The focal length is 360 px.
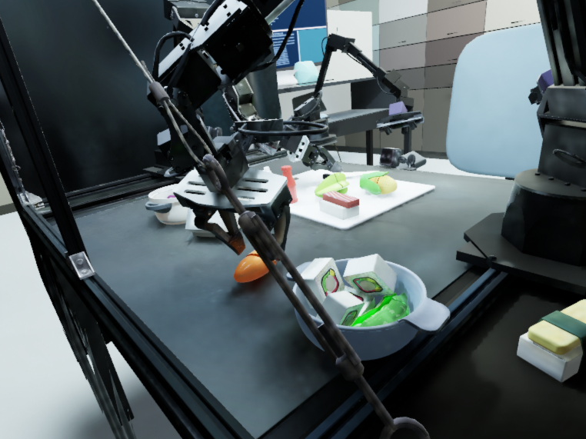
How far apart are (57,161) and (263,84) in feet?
2.735

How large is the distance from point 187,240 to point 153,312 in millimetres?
220

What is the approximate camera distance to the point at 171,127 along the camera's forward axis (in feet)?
1.077

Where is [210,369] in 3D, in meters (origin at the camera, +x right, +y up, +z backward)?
(-0.077, -0.139, -0.325)

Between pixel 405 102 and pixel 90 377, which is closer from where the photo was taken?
pixel 90 377

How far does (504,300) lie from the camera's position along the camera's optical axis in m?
0.379

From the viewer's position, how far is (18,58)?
0.892 m

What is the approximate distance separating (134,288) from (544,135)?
21.49 inches

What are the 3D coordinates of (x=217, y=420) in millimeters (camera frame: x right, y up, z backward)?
(-56, -149, -258)

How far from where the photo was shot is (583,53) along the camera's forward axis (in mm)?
340

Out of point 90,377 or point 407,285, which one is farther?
point 90,377

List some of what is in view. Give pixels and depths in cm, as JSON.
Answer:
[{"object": "orange carrot", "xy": [251, 272], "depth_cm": 45.0}, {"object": "omelette sushi", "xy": [545, 339], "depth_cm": 27.8}]

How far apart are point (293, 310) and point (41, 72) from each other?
3.111ft

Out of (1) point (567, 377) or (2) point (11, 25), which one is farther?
(2) point (11, 25)

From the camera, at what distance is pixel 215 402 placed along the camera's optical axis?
0.266 m

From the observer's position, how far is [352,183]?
83.5 centimetres

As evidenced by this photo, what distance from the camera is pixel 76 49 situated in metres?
0.983

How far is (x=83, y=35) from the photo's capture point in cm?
99.7
